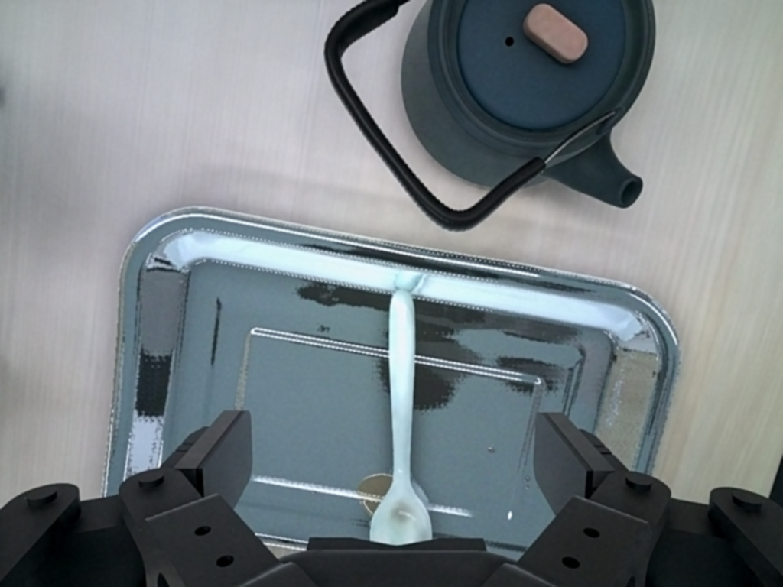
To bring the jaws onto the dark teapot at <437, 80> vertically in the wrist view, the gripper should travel 11.4 centimeters up.
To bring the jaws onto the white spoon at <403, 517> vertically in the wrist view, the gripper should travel 8.5 centimeters down.
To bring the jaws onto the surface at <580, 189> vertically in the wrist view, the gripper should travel 7.8 centimeters up.
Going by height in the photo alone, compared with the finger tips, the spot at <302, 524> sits lower.
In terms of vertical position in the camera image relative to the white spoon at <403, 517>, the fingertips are further up.
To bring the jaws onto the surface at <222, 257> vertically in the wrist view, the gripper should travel 4.9 centimeters up.
